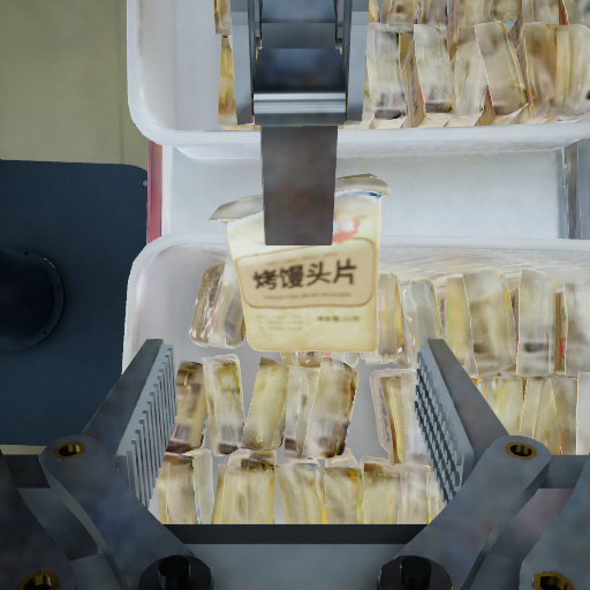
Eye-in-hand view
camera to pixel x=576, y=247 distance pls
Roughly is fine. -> ~16 in
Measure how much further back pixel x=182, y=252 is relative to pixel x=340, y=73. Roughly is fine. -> ~9 in
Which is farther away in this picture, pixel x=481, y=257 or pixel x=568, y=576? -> pixel x=481, y=257
